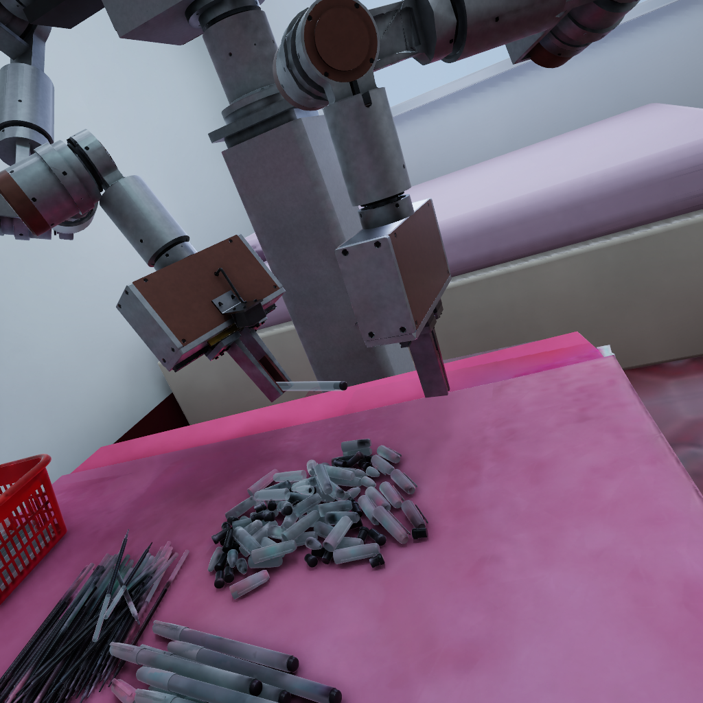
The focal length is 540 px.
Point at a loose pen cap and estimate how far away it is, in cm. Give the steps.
Position in the image: (338, 528)
Endpoints: (326, 549), (349, 518)
Span in pixels = √((349 − 326)² + (549 − 518)²) = 39 px
Real span ≈ 3.1 cm
Depth = focal length × real span / span in pixels = 540 × 3.1 / 39 = 42.9 cm
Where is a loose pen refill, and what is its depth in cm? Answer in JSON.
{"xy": [86, 572], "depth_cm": 53.0}
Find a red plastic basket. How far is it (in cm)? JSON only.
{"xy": [30, 479], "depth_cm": 59.2}
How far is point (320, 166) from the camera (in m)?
0.81
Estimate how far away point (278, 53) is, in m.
0.47
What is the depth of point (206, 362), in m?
1.94
